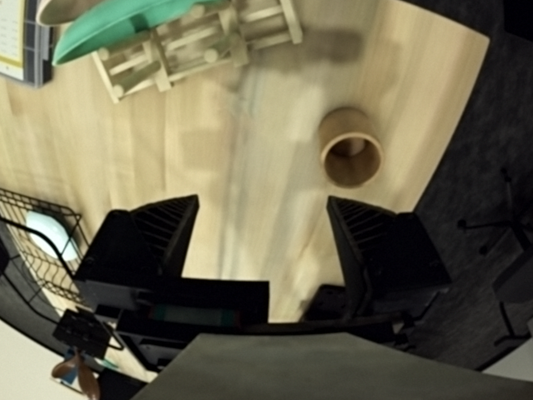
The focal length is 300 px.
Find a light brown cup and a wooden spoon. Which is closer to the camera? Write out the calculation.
Light brown cup: at (345, 151), depth ≈ 30.3 cm
Wooden spoon: at (68, 364), depth ≈ 53.4 cm
Depths: 30.3 < 53.4
Closer: light brown cup
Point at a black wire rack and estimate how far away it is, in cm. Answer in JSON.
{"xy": [63, 265], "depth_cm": 36.0}
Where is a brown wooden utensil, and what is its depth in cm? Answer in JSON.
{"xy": [91, 392], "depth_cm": 46.3}
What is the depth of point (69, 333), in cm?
54.9
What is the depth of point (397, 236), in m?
0.137
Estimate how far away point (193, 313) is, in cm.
9.0
